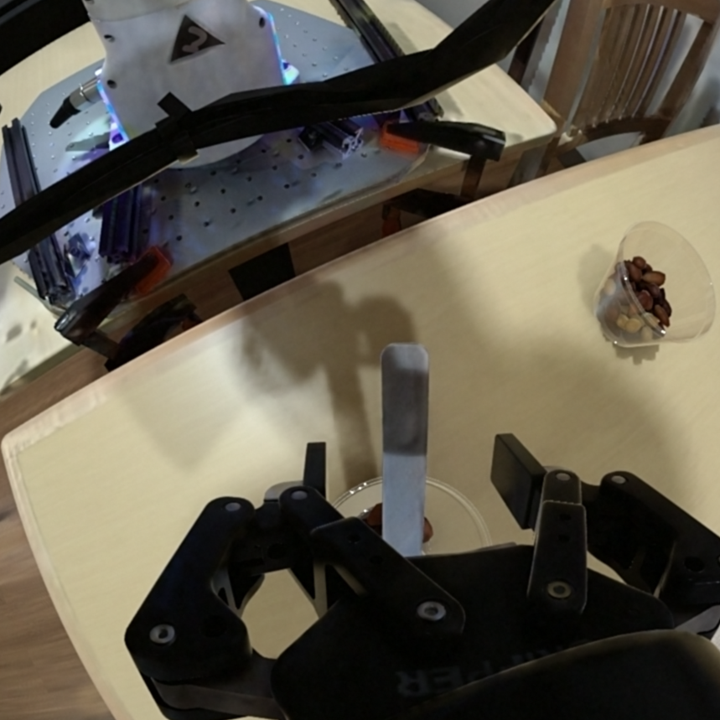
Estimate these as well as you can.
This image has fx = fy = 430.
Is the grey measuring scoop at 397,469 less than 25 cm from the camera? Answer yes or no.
Yes
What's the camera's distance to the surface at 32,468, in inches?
About 9.6 in.
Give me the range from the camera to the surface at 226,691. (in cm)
The camera is 5.9 cm from the surface at 226,691.
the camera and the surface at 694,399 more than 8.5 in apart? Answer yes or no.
Yes
